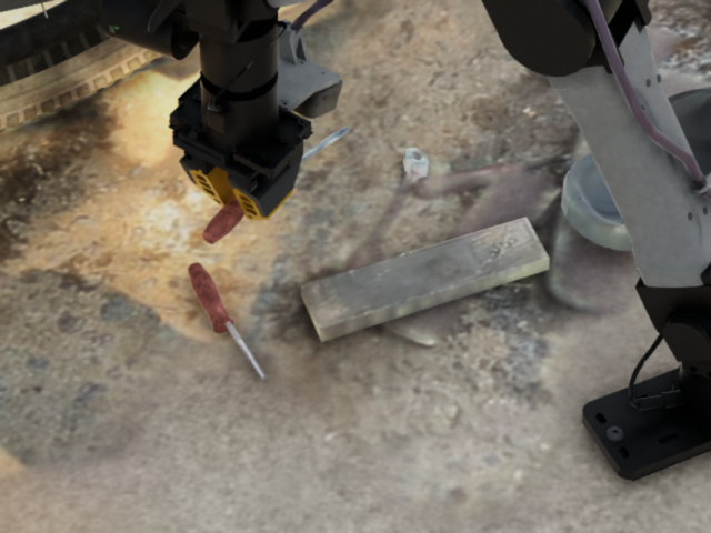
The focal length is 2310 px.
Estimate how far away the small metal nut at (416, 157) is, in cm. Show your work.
Real size ≈ 2.5 cm
Endpoints: (416, 147), (416, 177)
Size in pixels = 177 - 147 = 30 px
Depth = focal length * real size / size in pixels = 2310 * 2.5 / 30 = 192.5 cm
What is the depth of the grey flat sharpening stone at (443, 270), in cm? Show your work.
Real size ≈ 19.4 cm
Endpoints: (309, 313), (539, 240)
Size in pixels = sqrt((539 - 309)^2 + (313 - 240)^2) = 241 px
Depth = focal length * real size / size in pixels = 2310 * 19.4 / 241 = 186.0 cm
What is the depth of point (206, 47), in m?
1.649
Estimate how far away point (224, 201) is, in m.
1.788
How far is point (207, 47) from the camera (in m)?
1.647
